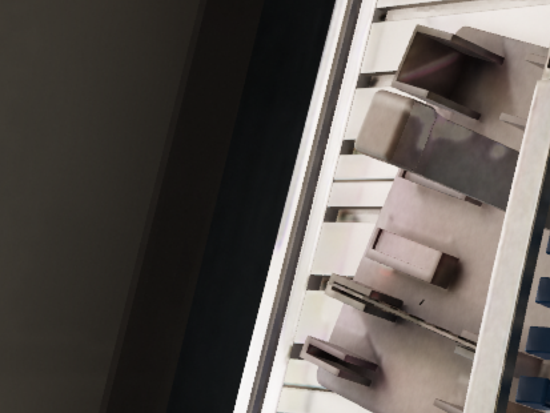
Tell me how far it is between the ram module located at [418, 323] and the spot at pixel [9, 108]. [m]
1.48
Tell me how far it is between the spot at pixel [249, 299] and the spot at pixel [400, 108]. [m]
1.61
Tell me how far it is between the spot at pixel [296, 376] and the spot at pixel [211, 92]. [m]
1.50
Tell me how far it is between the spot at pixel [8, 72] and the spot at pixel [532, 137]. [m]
1.70
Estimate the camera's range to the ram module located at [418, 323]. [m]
1.02
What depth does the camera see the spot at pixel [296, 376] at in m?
1.14
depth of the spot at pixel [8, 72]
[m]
2.44
